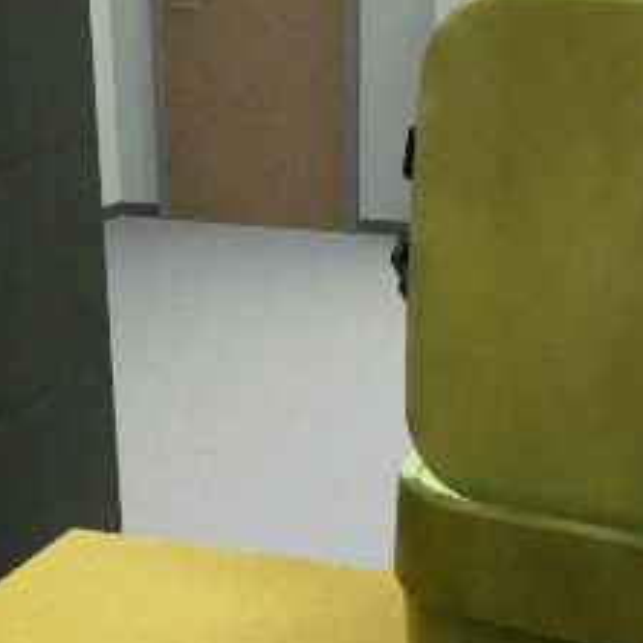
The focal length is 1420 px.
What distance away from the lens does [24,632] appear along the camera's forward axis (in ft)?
3.782

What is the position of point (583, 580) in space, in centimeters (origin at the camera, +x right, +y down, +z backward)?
(9.6, 9.5, -50.7)

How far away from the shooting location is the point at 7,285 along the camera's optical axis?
2207 millimetres

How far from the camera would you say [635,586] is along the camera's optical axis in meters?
0.497

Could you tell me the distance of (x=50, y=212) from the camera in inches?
92.09

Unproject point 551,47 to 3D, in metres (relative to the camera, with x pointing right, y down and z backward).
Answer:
(0.080, -0.094, -0.497)

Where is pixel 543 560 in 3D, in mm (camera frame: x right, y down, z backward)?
(82, 88, -513)

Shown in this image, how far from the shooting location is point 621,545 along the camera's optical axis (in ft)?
1.631

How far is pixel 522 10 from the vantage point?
500mm

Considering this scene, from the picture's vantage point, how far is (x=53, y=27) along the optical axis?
2325 mm

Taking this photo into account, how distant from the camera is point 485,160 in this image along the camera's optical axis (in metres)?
0.515

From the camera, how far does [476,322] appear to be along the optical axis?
527 mm
